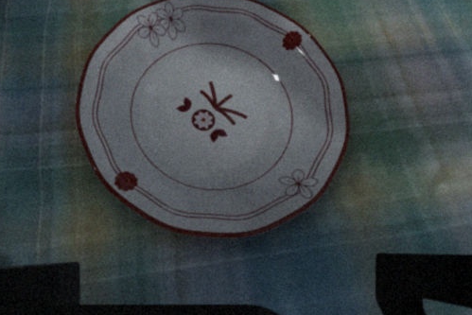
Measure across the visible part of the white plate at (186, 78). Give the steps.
True size ≈ 18.2 cm
Edges: (75, 105), (349, 124)
Size in pixels = √((349 − 75)² + (124 − 105)²) = 275 px
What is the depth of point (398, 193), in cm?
27.0
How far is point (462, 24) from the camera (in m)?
0.346
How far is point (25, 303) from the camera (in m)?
0.082
